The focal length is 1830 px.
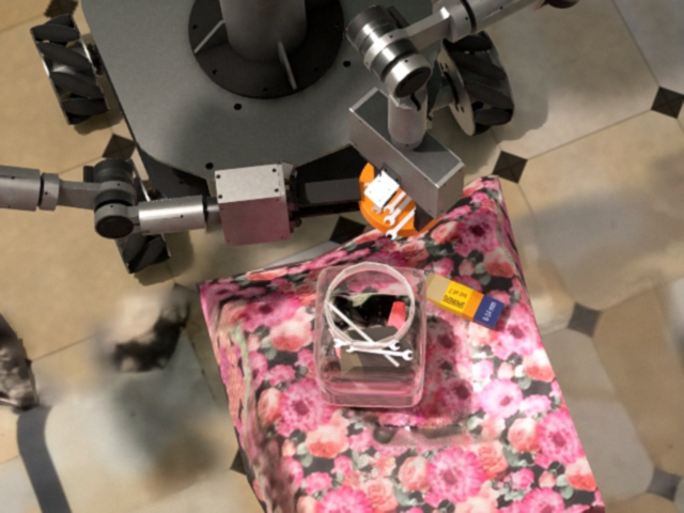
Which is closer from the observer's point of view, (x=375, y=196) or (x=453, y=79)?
(x=375, y=196)

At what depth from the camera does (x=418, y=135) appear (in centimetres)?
202.2

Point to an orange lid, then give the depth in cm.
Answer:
(369, 174), 228.5 cm

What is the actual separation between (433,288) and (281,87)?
58.7cm

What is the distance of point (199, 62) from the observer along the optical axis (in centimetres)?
291.3

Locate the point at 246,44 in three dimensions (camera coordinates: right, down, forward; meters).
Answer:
(-0.149, -0.331, 2.863)

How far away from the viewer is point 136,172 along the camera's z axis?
3.000 meters

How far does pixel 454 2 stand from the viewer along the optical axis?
1.961m

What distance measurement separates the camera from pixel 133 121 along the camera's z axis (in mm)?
2891

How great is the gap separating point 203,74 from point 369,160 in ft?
2.738

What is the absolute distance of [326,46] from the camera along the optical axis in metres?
2.915

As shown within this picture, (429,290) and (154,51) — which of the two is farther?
(154,51)

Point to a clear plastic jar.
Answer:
[336, 362]

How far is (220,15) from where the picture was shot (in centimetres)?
294.1

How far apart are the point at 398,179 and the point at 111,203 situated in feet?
1.271

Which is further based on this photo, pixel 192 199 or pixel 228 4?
pixel 228 4

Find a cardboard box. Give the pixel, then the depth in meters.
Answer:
(455, 297), 2.438 meters

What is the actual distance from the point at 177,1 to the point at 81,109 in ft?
0.933

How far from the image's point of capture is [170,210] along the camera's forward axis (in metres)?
2.261

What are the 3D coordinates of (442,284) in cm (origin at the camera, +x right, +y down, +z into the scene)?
(13.5, 3.8, 244.5)
